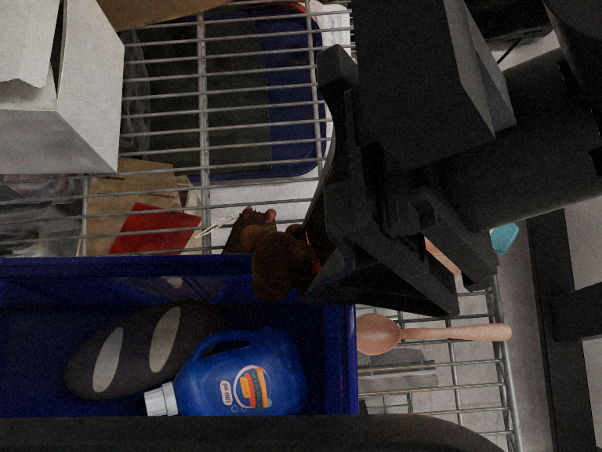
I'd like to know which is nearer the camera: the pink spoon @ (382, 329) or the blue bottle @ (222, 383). the blue bottle
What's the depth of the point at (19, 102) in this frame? 444mm
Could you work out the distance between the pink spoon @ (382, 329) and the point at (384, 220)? 345mm
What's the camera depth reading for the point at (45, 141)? 500mm
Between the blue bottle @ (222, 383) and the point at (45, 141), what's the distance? 250mm
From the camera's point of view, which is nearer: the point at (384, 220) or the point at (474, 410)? the point at (384, 220)
